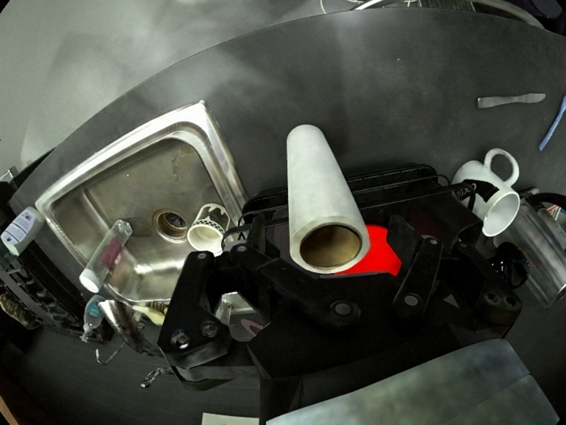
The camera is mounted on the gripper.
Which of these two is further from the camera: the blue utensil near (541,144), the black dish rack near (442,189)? I think the blue utensil.
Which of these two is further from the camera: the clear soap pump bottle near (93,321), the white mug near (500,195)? I think the clear soap pump bottle.
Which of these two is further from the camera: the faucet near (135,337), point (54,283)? I think point (54,283).
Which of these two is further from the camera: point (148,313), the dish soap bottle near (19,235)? I think point (148,313).
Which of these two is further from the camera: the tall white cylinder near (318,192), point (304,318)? I think the tall white cylinder near (318,192).
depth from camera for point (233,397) The camera is 44.9cm from point (233,397).
